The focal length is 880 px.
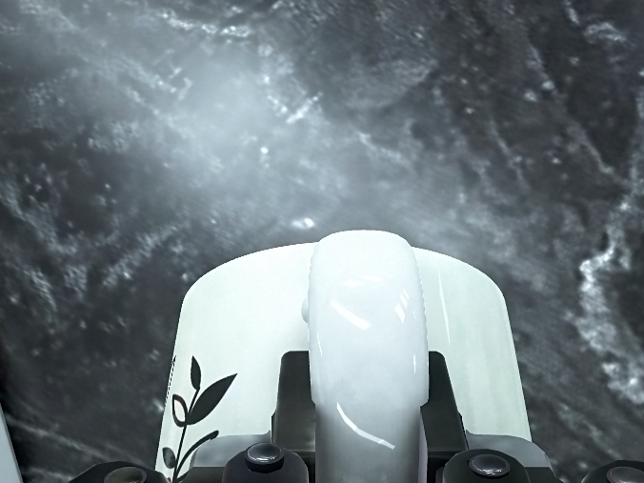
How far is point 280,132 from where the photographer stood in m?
0.321

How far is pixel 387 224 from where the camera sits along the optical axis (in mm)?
307

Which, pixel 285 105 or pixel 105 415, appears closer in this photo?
pixel 105 415

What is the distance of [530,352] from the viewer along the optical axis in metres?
0.288

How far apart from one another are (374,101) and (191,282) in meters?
0.095

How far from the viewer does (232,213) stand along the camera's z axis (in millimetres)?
309

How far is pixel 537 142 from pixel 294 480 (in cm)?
22.7

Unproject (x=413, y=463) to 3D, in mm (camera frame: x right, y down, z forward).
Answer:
(15, 36, 144)

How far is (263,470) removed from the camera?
120mm

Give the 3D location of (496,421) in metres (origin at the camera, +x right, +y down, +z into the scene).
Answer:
(0.039, 0.040, 0.197)

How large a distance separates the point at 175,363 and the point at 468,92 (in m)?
0.165

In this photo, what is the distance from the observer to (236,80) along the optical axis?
33.0 cm

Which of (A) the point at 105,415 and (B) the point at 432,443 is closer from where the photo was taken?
(B) the point at 432,443

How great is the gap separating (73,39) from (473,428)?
22.8 cm

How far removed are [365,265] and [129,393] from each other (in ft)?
0.509

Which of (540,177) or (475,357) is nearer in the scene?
(475,357)

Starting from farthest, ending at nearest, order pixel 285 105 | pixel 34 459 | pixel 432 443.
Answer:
1. pixel 285 105
2. pixel 34 459
3. pixel 432 443

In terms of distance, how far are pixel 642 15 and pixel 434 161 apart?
0.104 metres

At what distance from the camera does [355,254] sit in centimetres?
15.5

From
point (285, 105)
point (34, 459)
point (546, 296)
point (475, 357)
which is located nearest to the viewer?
point (475, 357)

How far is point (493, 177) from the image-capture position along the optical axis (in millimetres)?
314

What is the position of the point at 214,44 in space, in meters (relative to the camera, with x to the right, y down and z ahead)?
(-0.041, -0.075, 0.337)

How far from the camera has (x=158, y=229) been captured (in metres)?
0.306
